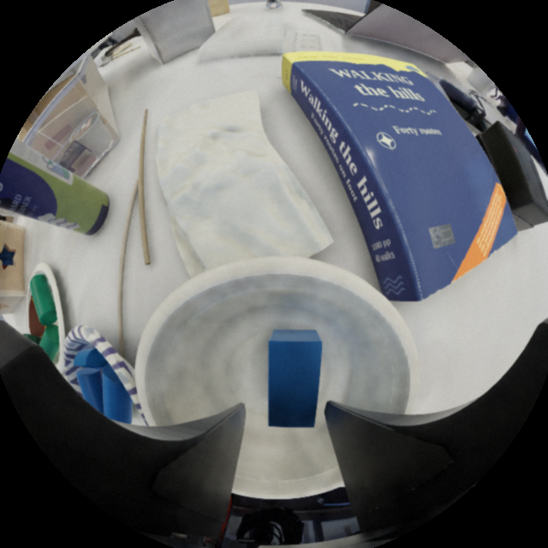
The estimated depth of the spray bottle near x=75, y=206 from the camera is 105 mm.
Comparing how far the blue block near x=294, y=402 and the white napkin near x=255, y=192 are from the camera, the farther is the white napkin.
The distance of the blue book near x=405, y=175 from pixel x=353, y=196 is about 43 mm.
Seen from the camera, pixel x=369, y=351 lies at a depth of 106 mm.
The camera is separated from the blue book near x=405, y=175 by 97 mm.
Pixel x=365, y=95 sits 102 mm from the camera.
